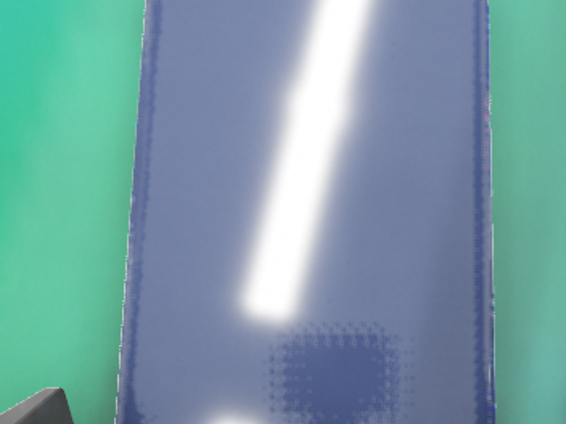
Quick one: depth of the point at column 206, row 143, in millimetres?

147 millimetres.

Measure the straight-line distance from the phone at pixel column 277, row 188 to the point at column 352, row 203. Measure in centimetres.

1.5 centimetres.

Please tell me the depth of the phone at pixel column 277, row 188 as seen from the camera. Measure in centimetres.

14.3 centimetres.

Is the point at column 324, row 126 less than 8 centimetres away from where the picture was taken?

No.

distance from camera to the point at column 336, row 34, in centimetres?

14.8 centimetres.

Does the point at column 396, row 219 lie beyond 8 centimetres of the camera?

Yes.

